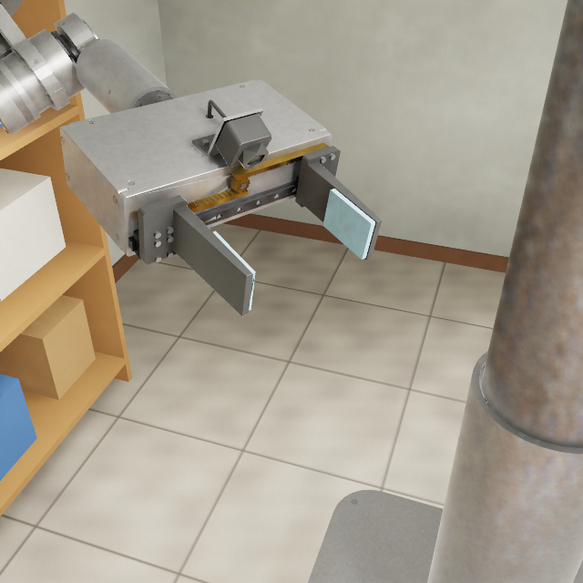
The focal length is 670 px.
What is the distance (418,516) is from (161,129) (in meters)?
1.022

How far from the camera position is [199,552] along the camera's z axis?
1.633 m

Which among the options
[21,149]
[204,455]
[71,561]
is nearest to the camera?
[71,561]

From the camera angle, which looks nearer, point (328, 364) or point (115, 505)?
point (115, 505)

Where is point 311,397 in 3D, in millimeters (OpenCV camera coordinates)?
(61, 331, 2074)

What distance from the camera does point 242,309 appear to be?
1.173ft

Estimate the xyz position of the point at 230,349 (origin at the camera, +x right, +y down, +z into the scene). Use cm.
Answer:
(-20.6, 19.7, 226.2)

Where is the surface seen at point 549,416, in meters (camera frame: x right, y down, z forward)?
(0.224, 0.109, 0.577)

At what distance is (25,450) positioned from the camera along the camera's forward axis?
176.6 cm

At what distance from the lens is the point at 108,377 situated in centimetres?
200.2

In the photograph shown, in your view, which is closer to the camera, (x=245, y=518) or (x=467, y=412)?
(x=467, y=412)

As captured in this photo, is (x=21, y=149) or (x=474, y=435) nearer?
(x=474, y=435)

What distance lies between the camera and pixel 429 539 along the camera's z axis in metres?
1.198

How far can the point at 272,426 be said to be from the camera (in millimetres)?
1973

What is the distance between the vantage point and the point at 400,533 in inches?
47.56

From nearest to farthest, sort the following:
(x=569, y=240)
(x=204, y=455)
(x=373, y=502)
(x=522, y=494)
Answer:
(x=569, y=240) → (x=522, y=494) → (x=373, y=502) → (x=204, y=455)

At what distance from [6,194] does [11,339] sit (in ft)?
1.205

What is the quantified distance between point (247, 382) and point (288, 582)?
2.295ft

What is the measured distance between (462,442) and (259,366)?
1534mm

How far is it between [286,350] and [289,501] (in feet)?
2.019

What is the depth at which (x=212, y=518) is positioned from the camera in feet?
5.617

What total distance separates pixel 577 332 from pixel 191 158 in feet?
1.083

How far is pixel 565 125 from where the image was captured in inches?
18.30
